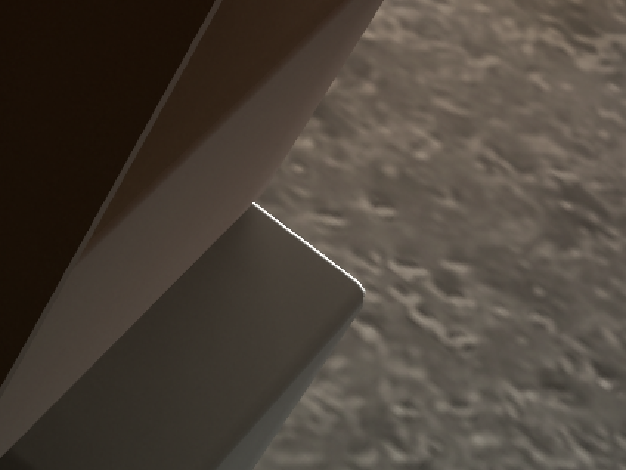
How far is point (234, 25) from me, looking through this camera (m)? about 0.489 meters
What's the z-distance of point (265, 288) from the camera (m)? about 0.557 meters
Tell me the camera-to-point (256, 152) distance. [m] about 0.526 meters
